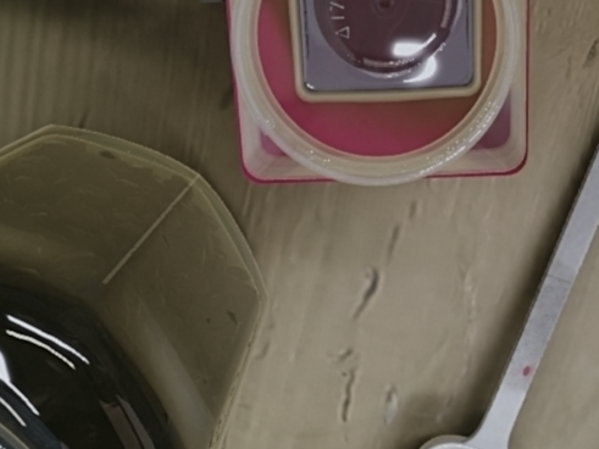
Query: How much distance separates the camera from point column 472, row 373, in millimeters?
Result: about 283 millimeters
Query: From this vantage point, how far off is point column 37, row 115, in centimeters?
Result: about 27.1 centimeters
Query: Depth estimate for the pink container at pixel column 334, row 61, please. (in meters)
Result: about 0.254 meters
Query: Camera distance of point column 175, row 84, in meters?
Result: about 0.263 meters
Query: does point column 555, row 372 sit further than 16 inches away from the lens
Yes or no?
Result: no
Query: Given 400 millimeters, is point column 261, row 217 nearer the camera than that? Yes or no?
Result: yes
